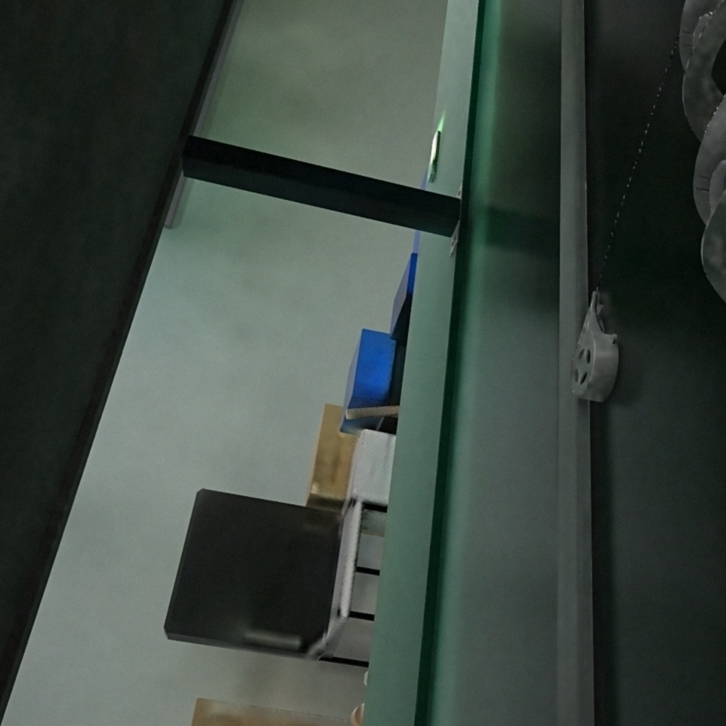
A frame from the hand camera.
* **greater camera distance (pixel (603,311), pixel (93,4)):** pixel (93,4)
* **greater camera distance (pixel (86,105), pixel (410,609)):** pixel (410,609)
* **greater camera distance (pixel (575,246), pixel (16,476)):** pixel (16,476)
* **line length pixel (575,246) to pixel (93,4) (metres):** 0.443
